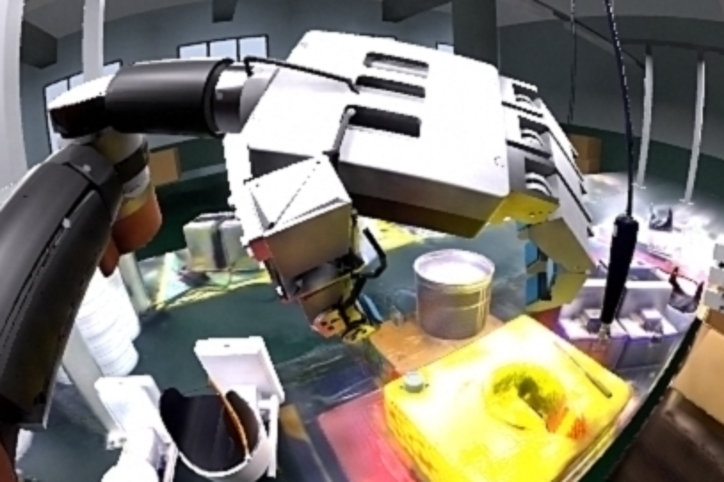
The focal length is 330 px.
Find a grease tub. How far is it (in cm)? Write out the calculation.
Pixel: (465, 278)
Edges: (416, 294), (490, 294)
Span in the image = 490 - 416 = 74 px
Physical span ≈ 11.5 cm
Depth = focal length × physical span / span in the image = 330 × 11.5 / 74 = 51.3 cm
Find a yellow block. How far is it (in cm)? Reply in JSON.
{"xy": [465, 393], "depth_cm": 38.7}
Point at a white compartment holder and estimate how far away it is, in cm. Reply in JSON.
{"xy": [651, 303], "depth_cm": 47.9}
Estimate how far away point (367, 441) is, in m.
0.416
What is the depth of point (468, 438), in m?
0.327
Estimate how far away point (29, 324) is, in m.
0.076
